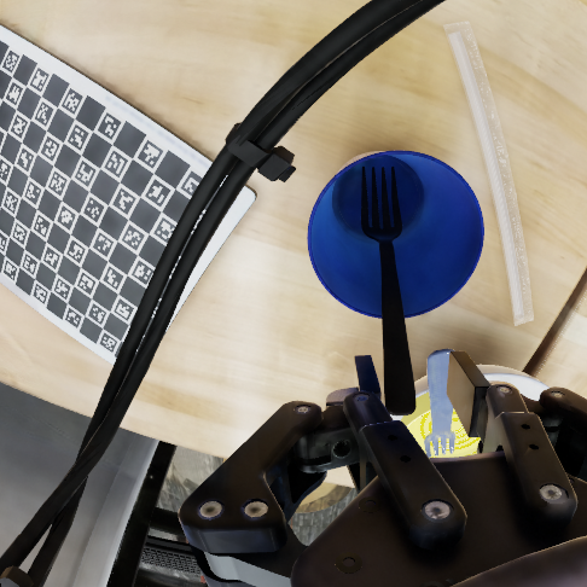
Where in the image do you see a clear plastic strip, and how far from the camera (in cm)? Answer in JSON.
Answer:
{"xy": [498, 176], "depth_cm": 23.4}

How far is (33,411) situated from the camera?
0.53m

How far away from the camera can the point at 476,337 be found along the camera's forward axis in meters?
0.30

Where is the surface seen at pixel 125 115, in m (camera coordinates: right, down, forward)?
(-0.119, -0.126, 0.241)

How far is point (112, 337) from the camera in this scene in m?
0.32

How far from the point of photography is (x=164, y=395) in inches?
13.78

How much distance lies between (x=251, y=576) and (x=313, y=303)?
0.23 m

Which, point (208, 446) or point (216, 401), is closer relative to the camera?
point (216, 401)

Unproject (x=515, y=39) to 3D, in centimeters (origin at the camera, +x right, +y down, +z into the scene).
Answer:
(13.7, -18.0, 19.8)

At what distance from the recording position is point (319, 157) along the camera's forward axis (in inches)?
9.90

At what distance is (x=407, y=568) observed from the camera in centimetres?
5.6

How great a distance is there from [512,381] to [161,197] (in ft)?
0.96

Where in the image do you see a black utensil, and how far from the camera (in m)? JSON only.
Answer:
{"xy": [399, 365], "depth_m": 0.171}

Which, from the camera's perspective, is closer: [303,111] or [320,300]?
[303,111]

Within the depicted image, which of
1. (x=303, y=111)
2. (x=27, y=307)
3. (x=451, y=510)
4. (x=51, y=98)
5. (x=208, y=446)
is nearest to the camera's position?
(x=451, y=510)

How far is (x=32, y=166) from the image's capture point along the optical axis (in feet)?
0.84

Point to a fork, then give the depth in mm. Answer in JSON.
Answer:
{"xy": [439, 428], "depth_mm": 262}

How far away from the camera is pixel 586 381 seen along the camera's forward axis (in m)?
0.30

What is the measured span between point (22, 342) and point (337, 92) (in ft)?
1.20
